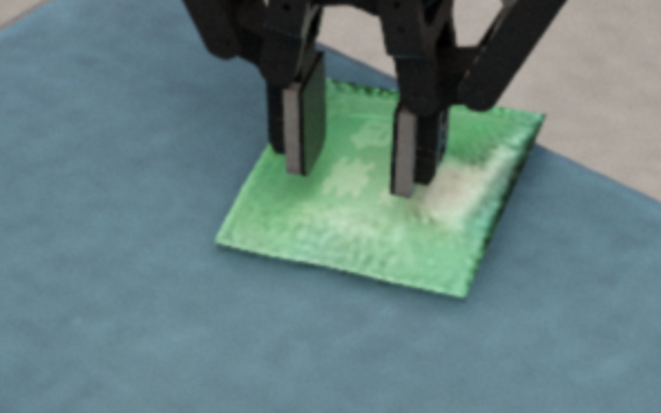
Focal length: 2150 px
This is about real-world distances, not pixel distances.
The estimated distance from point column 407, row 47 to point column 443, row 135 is 0.050 m.
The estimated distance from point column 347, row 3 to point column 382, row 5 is 0.017 m.
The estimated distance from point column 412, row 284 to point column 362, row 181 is 0.045 m.
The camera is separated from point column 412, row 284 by 0.695 m.
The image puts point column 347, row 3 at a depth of 0.643 m.
